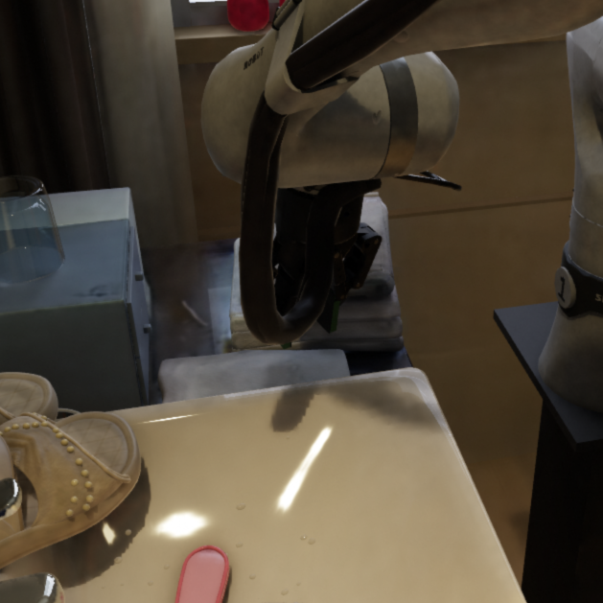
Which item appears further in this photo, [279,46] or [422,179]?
[422,179]

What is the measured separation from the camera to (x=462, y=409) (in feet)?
5.806

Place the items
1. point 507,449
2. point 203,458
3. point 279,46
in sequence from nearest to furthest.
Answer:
point 279,46
point 203,458
point 507,449

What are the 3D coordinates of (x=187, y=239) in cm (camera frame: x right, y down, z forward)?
(-17.0, -9.5, 141.9)

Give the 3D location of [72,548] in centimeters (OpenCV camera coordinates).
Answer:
(-16.4, 17.9, 69.5)

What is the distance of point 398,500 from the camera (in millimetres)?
689

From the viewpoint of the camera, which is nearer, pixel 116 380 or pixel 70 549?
pixel 70 549

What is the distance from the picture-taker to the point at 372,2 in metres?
0.423

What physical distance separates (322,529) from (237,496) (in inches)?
2.79

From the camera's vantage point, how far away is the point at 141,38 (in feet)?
4.050

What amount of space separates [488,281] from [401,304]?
0.164m

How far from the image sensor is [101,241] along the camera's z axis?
97.4 centimetres

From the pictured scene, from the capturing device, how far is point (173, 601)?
680mm

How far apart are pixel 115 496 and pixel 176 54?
831mm

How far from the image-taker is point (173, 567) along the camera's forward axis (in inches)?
27.32

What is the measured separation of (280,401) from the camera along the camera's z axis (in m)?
0.747

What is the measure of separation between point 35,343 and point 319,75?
51.0 centimetres
